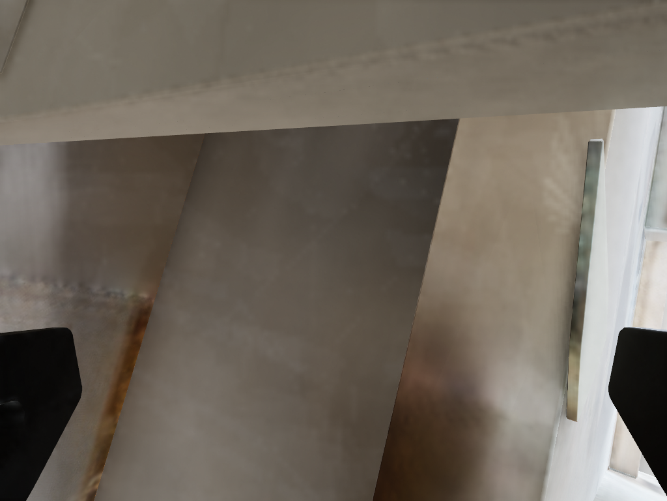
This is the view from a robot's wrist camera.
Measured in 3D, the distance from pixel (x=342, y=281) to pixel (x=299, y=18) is 43.6 centimeters.
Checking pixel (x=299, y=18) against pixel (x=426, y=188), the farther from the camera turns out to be pixel (x=426, y=188).
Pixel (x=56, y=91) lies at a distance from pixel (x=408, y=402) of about 13.3 centimeters.
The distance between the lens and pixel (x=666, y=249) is 29.8 centimeters.
